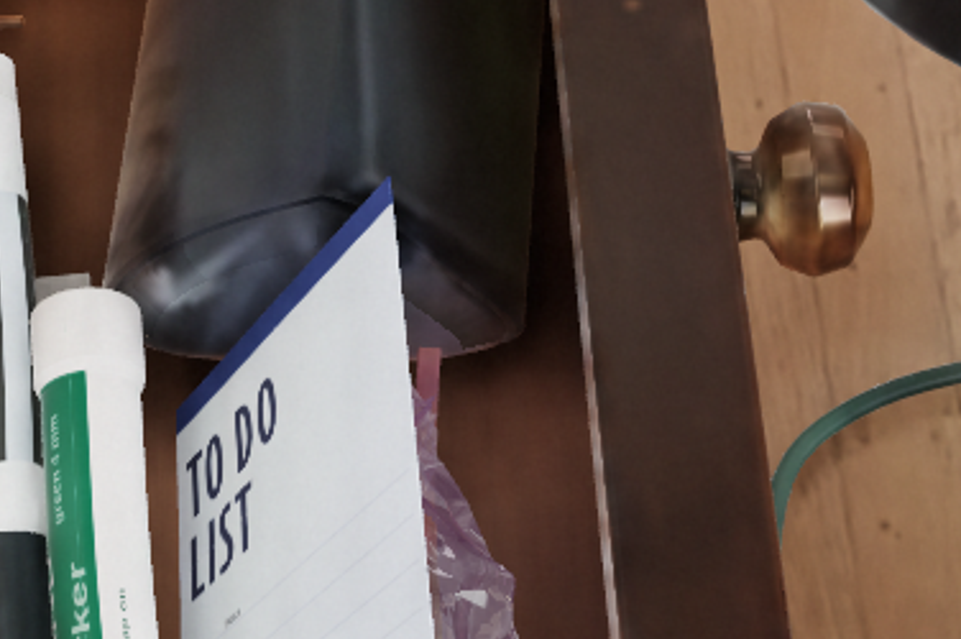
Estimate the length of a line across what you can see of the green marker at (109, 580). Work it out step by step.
Real span: about 1.6 cm
Opposite edges: (48, 585), (152, 577)
Apparent span = sqrt((152 - 48)^2 + (585 - 577)^2) = 104 px
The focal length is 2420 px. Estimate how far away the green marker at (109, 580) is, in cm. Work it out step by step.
Depth = focal length * real span / apparent span = 2420 * 1.6 / 104 = 37.2 cm
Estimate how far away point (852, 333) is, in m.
1.03
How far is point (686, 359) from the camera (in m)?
0.30
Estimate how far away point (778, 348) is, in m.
1.03
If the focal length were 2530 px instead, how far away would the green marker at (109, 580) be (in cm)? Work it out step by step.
Depth = focal length * real span / apparent span = 2530 * 1.6 / 104 = 38.9 cm
